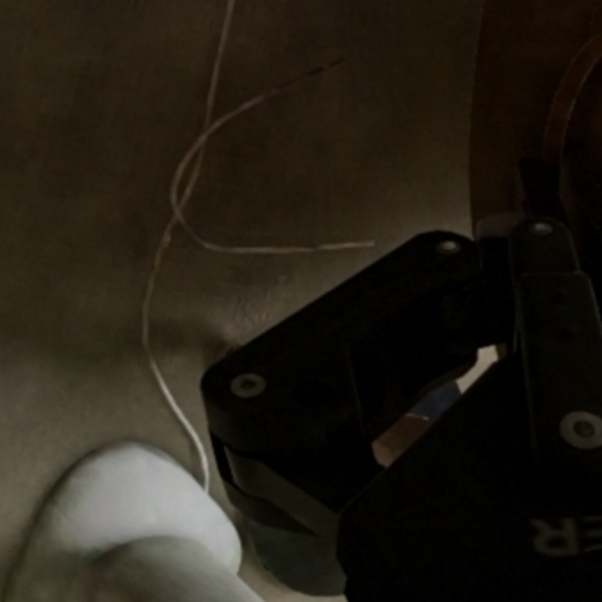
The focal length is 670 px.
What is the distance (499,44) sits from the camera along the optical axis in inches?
6.96

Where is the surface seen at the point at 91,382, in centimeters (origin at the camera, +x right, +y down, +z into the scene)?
(-19.3, 7.8, 60.0)

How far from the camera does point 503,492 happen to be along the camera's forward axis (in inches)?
2.96

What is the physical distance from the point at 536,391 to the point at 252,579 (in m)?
0.763

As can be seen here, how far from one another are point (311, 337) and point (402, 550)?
0.129 feet

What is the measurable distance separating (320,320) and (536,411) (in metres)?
0.039

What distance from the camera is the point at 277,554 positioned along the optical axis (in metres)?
0.745

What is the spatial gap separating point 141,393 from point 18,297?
0.152 m

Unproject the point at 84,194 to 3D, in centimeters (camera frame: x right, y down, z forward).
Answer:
(-18.8, -8.4, 55.8)

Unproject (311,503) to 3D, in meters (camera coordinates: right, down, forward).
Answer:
(0.001, 0.027, 0.089)

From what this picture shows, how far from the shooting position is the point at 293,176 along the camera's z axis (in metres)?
0.683

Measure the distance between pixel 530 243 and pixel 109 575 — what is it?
53.0cm

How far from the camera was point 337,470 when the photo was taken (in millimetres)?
91

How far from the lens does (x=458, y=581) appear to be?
0.066 m

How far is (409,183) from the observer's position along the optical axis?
2.571ft

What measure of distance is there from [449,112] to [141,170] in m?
0.408

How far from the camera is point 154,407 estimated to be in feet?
2.118

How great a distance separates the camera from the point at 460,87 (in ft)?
2.624
